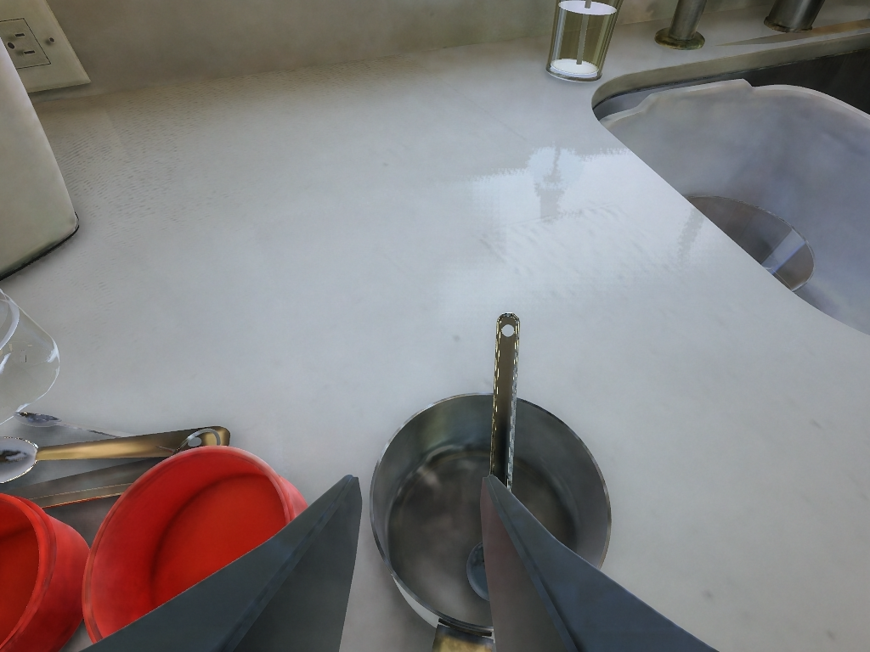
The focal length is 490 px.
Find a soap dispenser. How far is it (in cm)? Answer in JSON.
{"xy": [581, 19], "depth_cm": 45.8}
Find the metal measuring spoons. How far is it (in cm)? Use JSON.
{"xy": [11, 454], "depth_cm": 23.4}
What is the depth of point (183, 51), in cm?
48.6
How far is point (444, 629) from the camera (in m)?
0.152
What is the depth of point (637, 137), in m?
0.531
